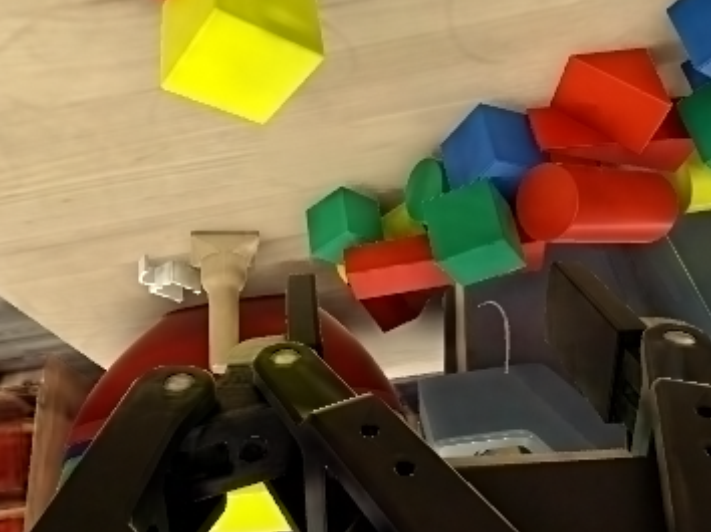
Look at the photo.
| the red cylinder block seen at 565,217 width | 2.9 cm |
| dist the red plank seen at 406,259 to the green block seen at 477,215 | 4.7 cm |
| the red cylinder block seen at 565,217 longest dimension | 6.7 cm |
